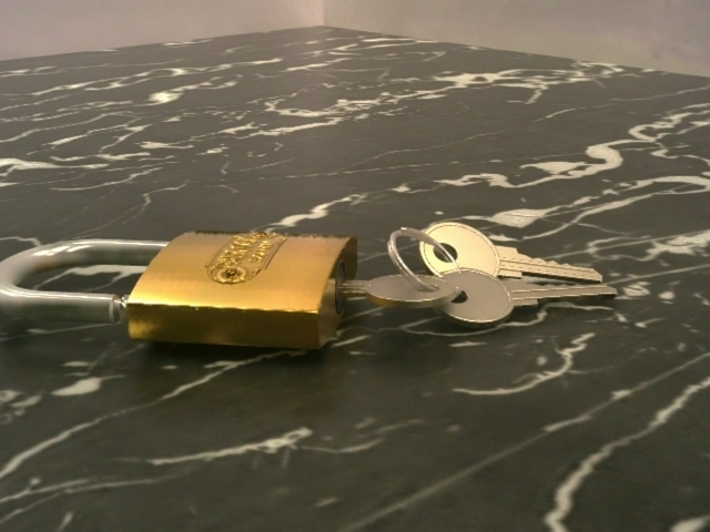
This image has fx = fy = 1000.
in the picture how much farther away pixel (x=523, y=365) is than pixel (x=688, y=520)
(Unit: cm) Answer in a sentence.
=> Pixel (x=523, y=365) is farther by 5.1 cm.
Could you figure out which of the large brass padlock at (x=225, y=295) and pixel (x=678, y=242) is farther away? Answer in a sentence.
=> Pixel (x=678, y=242) is more distant.
Is pixel (x=642, y=493) at less than 30 cm from the camera? Write 1 for yes and 0 for no.
=> 1
Which is the more faraway one, pixel (x=166, y=150) or pixel (x=692, y=492)? Answer in a sentence.
=> My answer is pixel (x=166, y=150).
What's the range from the camera to pixel (x=108, y=207) in cm? Answer in a sentence.
=> Pixel (x=108, y=207) sits about 30.7 cm away.
In three-dimensional space, how far apart are the large brass padlock at (x=225, y=295) and pixel (x=642, y=493) in cm? Tell me briefly.
=> roughly 9.0 cm
